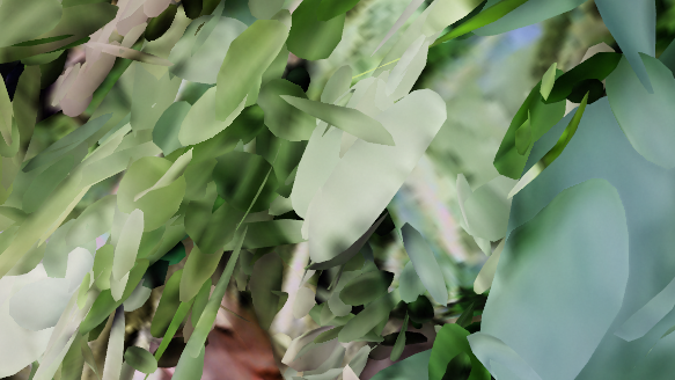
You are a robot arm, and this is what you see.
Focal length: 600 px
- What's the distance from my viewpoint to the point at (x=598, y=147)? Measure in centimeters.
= 14.4
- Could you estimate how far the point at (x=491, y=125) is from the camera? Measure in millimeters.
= 170
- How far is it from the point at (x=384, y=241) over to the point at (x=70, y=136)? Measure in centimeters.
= 11.3
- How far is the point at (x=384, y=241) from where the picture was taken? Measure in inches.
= 7.8
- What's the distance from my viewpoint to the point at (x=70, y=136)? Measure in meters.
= 0.205
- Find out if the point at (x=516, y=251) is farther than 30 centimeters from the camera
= no
